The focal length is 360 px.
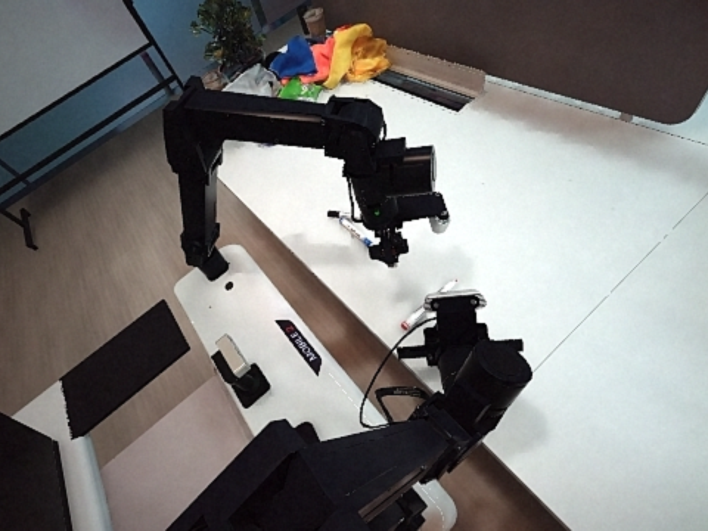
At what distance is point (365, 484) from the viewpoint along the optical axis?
22.2cm

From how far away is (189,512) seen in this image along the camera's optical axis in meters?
0.20

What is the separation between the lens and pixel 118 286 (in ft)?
6.34

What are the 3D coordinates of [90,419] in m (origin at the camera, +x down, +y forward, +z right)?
(0.308, 0.670, -0.527)

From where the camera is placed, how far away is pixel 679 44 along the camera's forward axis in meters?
0.65

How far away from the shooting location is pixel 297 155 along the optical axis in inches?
39.00

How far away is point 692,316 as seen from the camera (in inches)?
22.10

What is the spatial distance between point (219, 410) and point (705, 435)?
28.59 inches

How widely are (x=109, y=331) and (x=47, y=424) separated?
126.3 cm

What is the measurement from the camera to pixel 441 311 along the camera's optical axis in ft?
1.55

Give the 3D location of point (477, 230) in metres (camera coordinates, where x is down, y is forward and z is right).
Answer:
(-0.068, 0.723, 0.237)

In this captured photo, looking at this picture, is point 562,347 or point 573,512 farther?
point 562,347

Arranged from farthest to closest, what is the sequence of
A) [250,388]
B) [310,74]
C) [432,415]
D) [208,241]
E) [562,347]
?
[310,74], [208,241], [250,388], [562,347], [432,415]

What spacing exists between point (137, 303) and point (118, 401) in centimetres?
134.9

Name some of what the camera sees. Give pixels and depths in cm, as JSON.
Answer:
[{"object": "plant", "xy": [232, 58], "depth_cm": 110.1}, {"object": "yellow bag", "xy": [356, 64], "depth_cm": 111.7}, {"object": "coral cloth", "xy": [325, 56], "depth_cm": 112.3}, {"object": "blue cloth", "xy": [286, 61], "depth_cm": 110.1}]

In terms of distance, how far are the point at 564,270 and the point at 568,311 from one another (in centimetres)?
7.8

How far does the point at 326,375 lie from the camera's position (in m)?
0.62

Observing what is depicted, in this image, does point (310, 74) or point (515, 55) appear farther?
point (310, 74)
